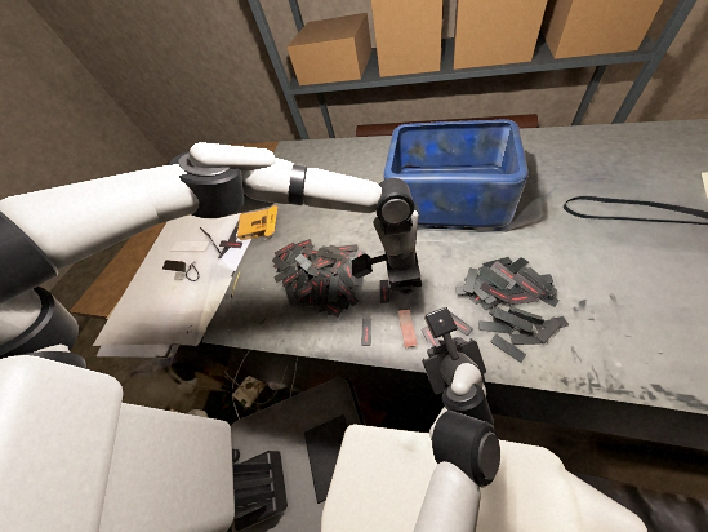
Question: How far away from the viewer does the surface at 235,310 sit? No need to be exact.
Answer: 30 in

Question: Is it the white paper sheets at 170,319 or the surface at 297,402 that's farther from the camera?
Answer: The surface at 297,402

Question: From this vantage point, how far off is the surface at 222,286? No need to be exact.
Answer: 32 in

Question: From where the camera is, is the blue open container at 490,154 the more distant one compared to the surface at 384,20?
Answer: No

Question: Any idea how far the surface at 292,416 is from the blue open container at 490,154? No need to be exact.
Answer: 43 in

